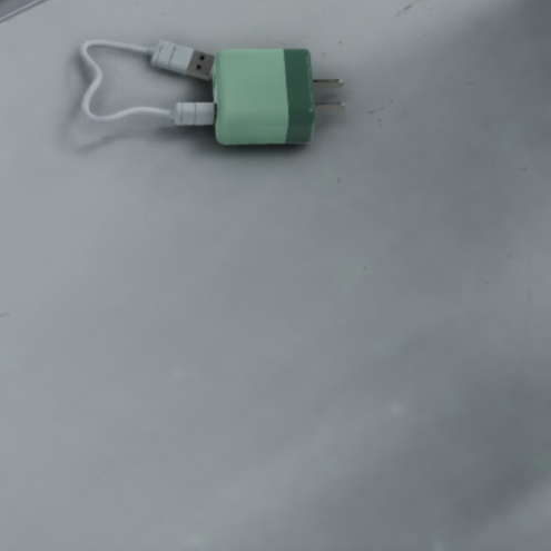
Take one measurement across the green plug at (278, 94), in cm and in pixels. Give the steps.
True size ~ 4.5 cm
Endpoints: (278, 49), (280, 143)
Size in pixels = sqrt((280 - 278)**2 + (143 - 49)**2) = 94 px
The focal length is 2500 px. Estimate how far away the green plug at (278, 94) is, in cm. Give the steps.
Distance from the camera = focal length * true size / size in pixels = 2500 * 4.5 / 94 = 119.7 cm
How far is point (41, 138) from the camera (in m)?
1.194
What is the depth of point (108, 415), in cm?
112.2
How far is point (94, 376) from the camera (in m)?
1.132
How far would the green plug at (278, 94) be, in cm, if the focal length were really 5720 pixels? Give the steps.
Distance from the camera = focal length * true size / size in pixels = 5720 * 4.5 / 94 = 273.8 cm
